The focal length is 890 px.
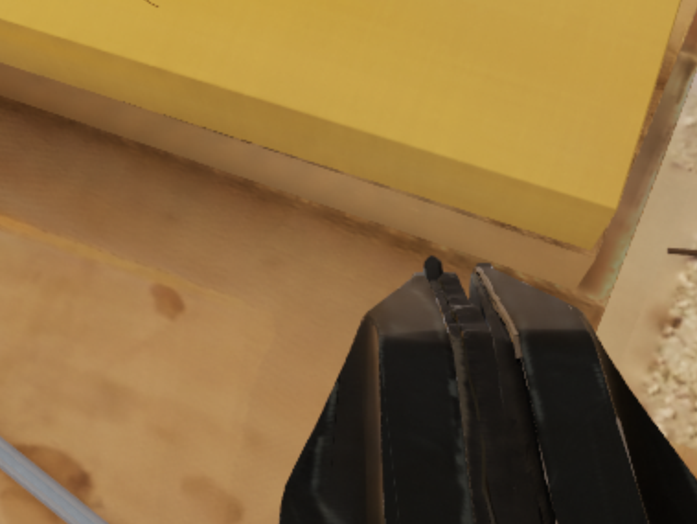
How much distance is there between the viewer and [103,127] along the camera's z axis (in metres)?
0.293

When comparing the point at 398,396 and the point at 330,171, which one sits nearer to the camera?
the point at 398,396

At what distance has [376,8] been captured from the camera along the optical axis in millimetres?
237

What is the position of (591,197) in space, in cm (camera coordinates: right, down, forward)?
(5.9, -1.5, 21.7)

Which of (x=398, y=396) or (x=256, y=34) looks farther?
(x=256, y=34)

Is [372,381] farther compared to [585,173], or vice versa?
[585,173]

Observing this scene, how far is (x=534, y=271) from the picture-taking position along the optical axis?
269 mm

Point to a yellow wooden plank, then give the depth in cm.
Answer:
(486, 74), 22.9 cm

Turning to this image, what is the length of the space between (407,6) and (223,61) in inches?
1.98

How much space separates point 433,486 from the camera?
64mm

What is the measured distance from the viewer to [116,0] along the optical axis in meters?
0.241

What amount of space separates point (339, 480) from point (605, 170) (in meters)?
0.165

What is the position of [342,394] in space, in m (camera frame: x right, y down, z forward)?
(-0.001, 0.012, 0.080)

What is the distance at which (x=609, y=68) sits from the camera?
0.228 meters

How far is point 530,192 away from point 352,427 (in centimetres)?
15.7

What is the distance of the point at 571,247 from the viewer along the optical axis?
245mm

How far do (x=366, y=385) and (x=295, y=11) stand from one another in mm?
177

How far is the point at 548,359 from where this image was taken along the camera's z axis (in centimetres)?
7.4
